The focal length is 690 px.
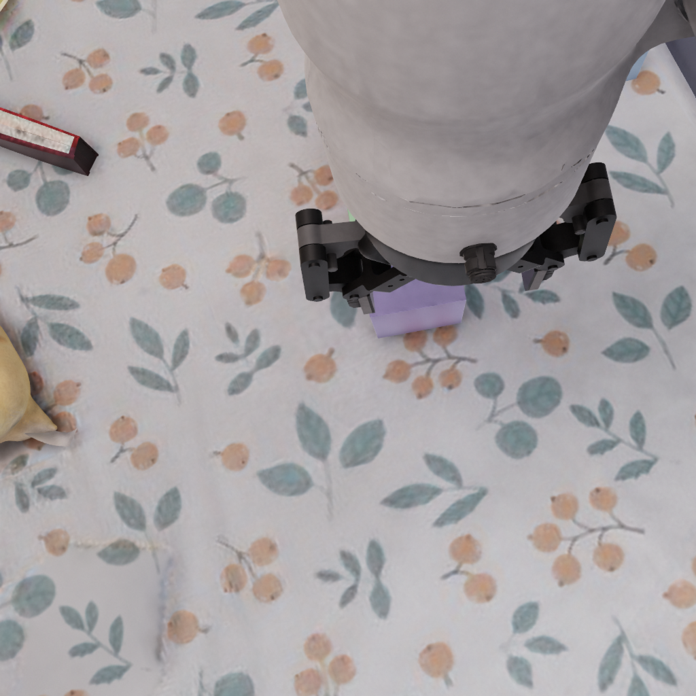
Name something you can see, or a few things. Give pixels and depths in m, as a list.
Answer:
- dark red slab (23, 132): 0.618 m

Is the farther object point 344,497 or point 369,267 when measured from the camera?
point 344,497

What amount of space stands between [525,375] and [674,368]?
0.113 m

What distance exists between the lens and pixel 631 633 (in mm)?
497

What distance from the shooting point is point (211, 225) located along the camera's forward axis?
606 millimetres

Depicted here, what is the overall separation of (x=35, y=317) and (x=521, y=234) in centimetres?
51.1

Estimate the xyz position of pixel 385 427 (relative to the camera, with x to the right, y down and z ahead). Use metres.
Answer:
(0.030, 0.064, 0.551)

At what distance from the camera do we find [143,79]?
64.6cm

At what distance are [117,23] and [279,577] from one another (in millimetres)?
535

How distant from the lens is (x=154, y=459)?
0.568 meters

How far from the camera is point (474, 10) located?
11.1 cm

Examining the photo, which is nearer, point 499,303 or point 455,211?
point 455,211

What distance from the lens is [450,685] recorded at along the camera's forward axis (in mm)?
505

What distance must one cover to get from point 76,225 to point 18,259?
6.0 centimetres

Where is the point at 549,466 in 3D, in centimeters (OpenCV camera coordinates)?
(15.5, 9.1, 52.9)

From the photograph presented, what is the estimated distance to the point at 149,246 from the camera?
0.608 m

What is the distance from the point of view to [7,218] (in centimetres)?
63.0

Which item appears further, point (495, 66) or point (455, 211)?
point (455, 211)
